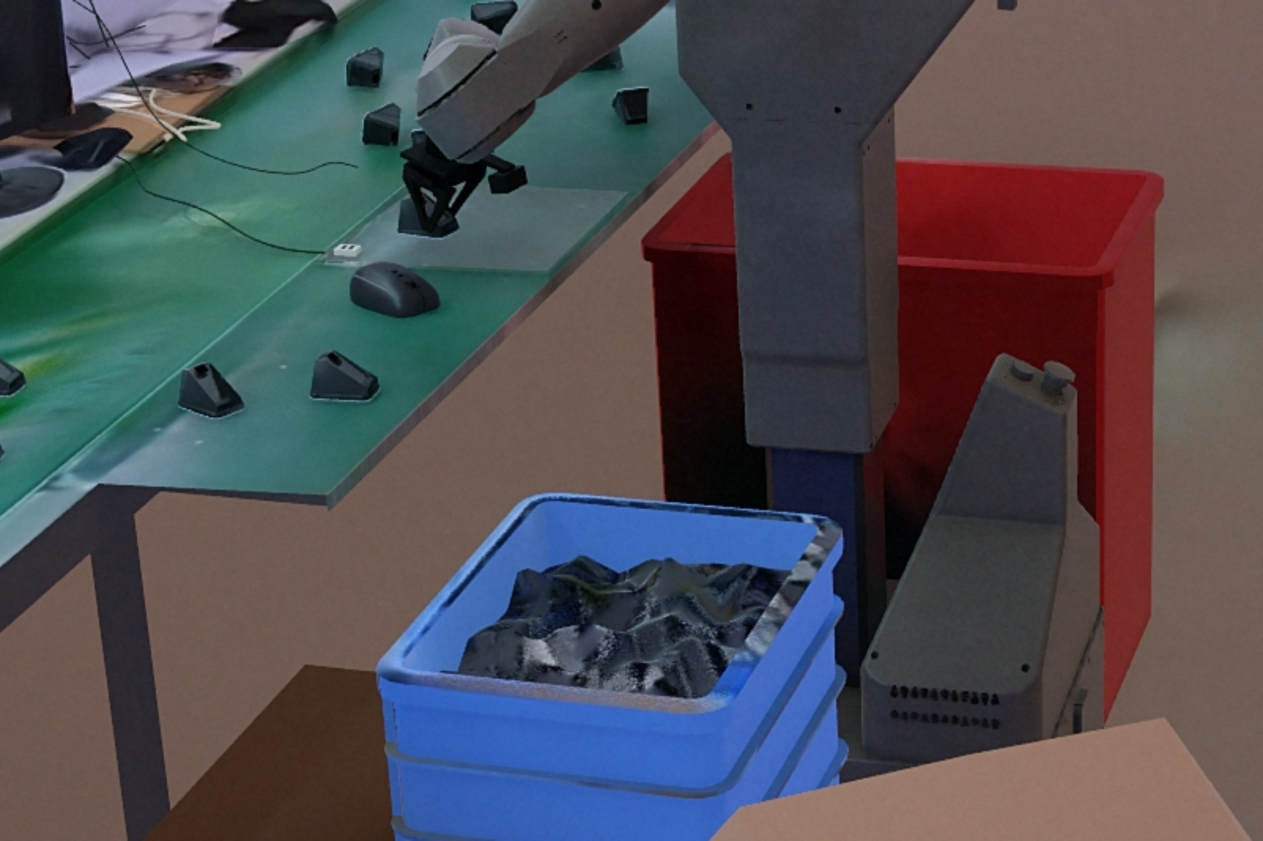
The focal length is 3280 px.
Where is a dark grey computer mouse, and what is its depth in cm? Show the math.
Pixel: (403, 293)
Edge pixels: (351, 277), (440, 304)
Size in the image = √((440 − 351)² + (304 − 277)²) = 93 px
True size ≈ 11.3 cm
Depth = focal length × true size ÷ size in the image = 3280 × 11.3 ÷ 93 = 398.5 cm
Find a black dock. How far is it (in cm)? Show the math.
Pixel: (334, 374)
Edge pixels: (313, 374), (377, 378)
Size in the image = √((377 − 313)² + (378 − 374)²) = 64 px
True size ≈ 6.9 cm
Depth = focal length × true size ÷ size in the image = 3280 × 6.9 ÷ 64 = 353.6 cm
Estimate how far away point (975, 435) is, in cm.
391.4
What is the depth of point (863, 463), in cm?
396.3
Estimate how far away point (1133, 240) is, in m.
4.303
